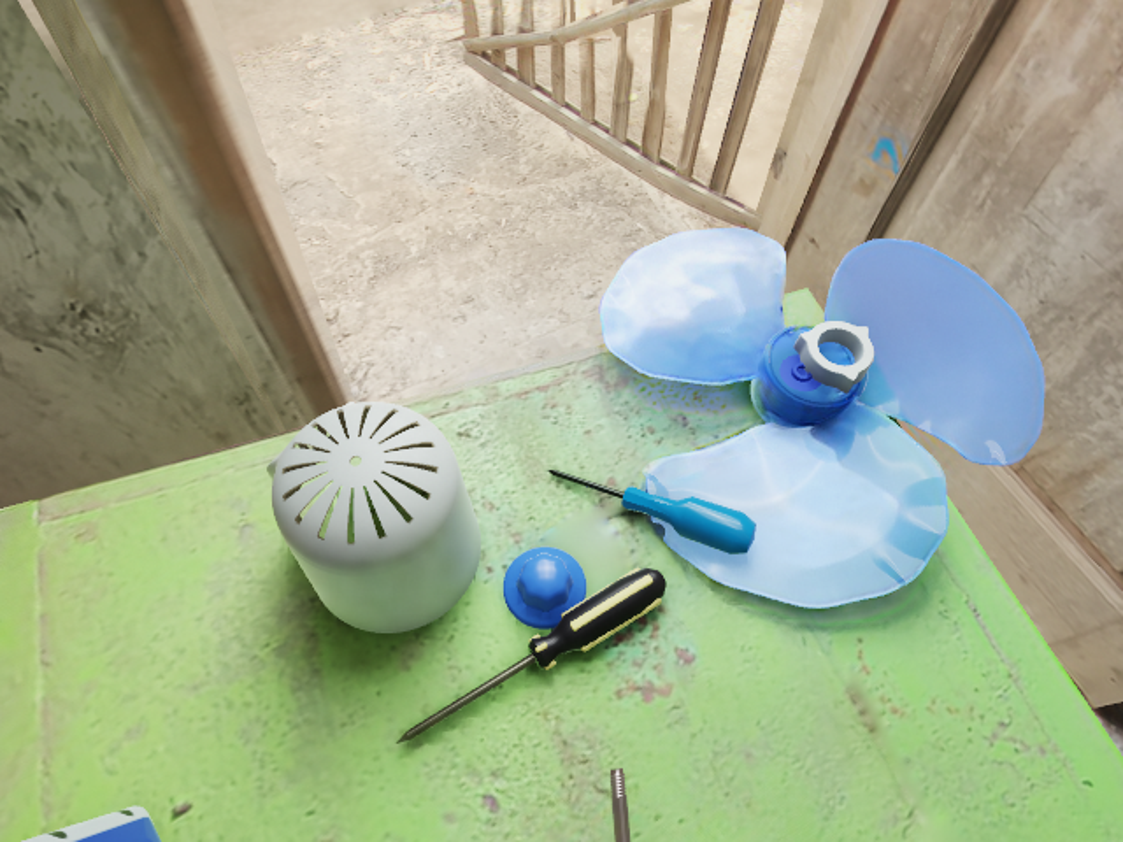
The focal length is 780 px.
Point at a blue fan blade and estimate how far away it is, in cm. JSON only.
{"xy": [820, 514], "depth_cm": 53.3}
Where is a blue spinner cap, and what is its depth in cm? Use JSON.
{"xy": [537, 595], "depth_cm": 49.6}
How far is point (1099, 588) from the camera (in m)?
0.970
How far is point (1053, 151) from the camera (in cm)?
79.3
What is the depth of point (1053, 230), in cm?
82.9
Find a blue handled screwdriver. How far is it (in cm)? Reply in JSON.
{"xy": [709, 516], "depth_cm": 51.4}
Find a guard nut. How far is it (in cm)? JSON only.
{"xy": [825, 376], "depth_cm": 55.1}
